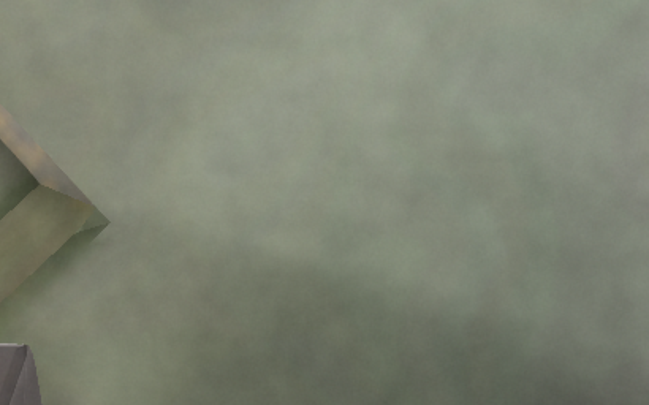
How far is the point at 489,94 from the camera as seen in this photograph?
0.11 metres

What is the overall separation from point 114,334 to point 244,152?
1.3 centimetres

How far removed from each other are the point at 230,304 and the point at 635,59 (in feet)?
0.09

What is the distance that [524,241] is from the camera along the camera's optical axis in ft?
0.36

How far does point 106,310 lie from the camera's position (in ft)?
0.36

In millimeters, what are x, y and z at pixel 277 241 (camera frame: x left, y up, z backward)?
(3, -2, -110)

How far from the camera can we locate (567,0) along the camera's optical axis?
11.1 centimetres

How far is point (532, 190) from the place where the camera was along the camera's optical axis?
0.359 ft

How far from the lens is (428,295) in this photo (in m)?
0.11

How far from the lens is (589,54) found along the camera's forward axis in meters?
0.11

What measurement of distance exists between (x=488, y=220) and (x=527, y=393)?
0.01 metres

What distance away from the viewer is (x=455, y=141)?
0.11 m

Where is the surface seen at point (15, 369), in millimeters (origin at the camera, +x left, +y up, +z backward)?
(14, -8, -86)

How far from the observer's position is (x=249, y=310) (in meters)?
0.11

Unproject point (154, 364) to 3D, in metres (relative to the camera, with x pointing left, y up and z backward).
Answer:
(0.010, -0.010, -0.109)
